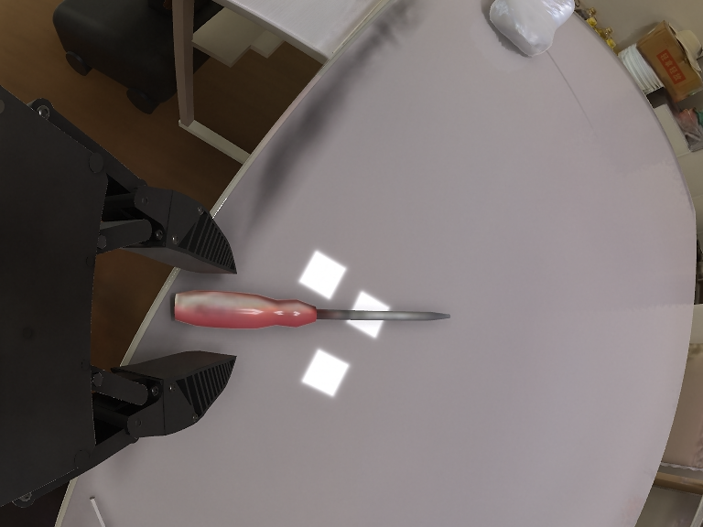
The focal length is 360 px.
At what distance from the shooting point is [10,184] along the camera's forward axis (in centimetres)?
4.5

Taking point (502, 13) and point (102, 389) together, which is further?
point (502, 13)

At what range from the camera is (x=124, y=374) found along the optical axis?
109mm

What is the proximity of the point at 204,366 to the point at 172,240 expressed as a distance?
0.056m

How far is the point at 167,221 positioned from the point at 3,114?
0.079m

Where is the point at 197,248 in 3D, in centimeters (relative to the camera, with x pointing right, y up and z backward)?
(-6.4, 0.6, -14.0)

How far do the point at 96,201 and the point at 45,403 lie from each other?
0.157 feet

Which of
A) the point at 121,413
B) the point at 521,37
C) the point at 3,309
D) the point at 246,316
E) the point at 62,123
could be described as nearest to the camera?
the point at 3,309

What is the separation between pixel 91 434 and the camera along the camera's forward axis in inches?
2.50

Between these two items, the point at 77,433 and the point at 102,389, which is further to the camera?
the point at 102,389

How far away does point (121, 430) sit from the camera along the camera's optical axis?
8.9cm

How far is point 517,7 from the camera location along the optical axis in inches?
11.17

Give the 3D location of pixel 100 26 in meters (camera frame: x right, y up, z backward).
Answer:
(-0.612, 0.578, -0.579)

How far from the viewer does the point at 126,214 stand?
0.105m

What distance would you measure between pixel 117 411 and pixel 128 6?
0.988m

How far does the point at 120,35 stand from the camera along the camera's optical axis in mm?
600

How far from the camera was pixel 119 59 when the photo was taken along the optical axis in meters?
0.630
